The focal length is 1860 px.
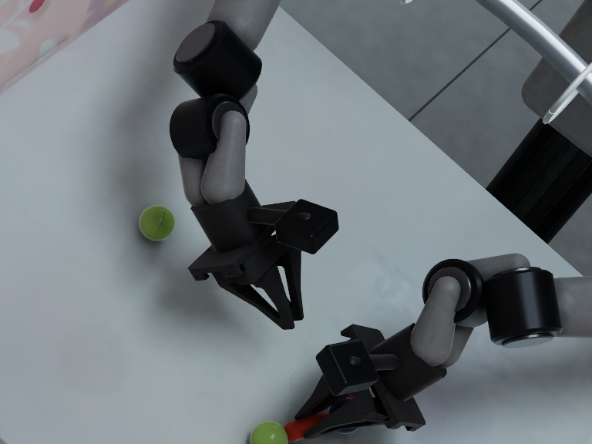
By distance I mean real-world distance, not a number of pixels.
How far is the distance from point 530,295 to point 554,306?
27 millimetres

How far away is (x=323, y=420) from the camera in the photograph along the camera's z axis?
1.72 meters

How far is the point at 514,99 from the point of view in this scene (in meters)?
3.10

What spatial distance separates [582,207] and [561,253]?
0.351 ft

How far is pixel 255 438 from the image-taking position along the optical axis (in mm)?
1719

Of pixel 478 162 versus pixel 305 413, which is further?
pixel 478 162

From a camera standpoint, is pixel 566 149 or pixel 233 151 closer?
pixel 233 151

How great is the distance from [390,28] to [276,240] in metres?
1.45

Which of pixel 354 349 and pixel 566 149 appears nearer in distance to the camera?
pixel 354 349

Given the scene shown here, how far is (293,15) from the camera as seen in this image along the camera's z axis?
3.03 metres

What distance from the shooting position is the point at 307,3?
3057 mm

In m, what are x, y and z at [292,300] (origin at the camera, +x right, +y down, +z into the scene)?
(-0.003, 0.072, 1.724)

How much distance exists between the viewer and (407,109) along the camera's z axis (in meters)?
3.01

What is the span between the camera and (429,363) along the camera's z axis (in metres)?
1.67

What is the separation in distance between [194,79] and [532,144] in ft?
2.02

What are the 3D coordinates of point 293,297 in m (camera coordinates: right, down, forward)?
(-0.002, 0.069, 1.720)

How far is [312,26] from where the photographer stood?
3.03 m

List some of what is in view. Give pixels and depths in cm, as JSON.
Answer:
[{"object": "green ball", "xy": [155, 218], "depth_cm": 179.8}]
